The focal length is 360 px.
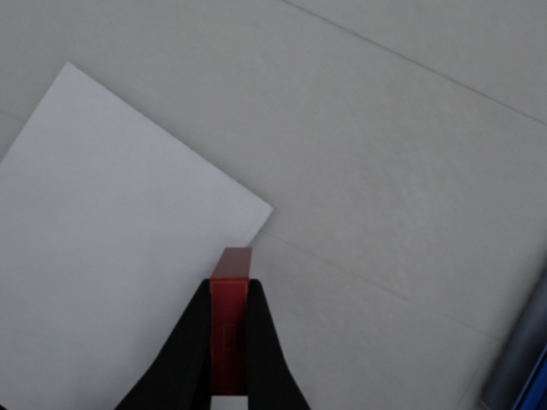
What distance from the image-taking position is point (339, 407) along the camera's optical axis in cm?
16.9

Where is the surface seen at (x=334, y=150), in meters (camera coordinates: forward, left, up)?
(0.154, -0.026, 0.023)

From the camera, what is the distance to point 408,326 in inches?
6.48

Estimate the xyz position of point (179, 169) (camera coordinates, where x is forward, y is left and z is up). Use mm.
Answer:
(151, 40, 15)

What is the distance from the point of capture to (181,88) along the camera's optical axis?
0.149m

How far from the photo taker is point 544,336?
5.90 inches

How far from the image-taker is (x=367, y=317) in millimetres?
164

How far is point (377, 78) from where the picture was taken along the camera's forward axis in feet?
0.493

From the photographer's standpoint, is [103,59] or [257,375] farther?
[103,59]

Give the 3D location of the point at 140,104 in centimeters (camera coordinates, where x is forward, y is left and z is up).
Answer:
(15.0, 5.6, 4.2)

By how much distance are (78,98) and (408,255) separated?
0.509 feet

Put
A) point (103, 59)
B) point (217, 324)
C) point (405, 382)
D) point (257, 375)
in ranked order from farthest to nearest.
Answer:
point (405, 382)
point (103, 59)
point (217, 324)
point (257, 375)

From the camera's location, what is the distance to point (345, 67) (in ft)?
0.490

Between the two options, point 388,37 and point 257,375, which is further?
point 388,37

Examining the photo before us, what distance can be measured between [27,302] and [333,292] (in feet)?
0.442

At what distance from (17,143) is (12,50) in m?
0.039

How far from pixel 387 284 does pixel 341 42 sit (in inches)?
4.13

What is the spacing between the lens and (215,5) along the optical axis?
0.476ft

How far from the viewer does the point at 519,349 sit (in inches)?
6.24

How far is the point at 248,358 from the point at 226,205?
86 mm

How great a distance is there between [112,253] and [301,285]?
0.273ft

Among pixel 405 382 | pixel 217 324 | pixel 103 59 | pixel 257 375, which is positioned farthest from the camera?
pixel 405 382

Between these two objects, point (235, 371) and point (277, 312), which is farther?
point (277, 312)
